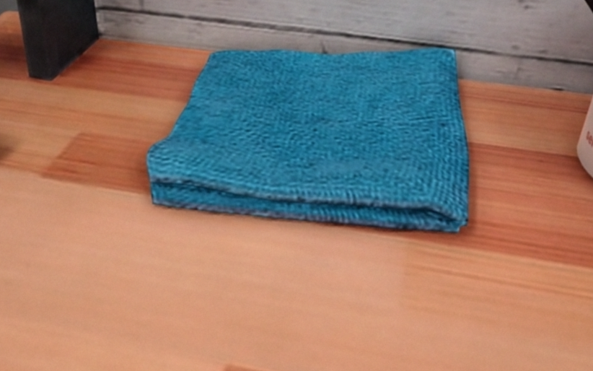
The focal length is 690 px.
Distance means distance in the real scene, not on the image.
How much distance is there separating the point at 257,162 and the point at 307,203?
0.02 metres

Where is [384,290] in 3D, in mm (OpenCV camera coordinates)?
(25, 30, 195)

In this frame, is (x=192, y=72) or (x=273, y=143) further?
(x=192, y=72)

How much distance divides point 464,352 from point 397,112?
105mm

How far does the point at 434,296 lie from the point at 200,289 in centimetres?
6.5

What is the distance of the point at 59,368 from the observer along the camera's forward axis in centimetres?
17.0

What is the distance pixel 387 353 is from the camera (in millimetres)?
177

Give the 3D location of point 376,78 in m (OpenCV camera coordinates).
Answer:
(0.033, -0.043, 0.279)

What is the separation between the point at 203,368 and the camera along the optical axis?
0.561ft

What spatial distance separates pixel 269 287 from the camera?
7.65 inches

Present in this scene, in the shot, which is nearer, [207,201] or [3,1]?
[207,201]

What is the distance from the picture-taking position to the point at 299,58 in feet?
0.96

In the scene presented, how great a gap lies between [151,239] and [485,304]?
0.325 feet

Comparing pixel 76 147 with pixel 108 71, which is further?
pixel 108 71

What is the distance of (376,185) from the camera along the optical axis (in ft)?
0.72

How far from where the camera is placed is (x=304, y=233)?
21.4 cm

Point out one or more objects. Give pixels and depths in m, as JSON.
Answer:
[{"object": "blue folded cloth", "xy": [287, 113], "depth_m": 0.257}]

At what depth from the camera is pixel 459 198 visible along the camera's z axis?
0.707 feet
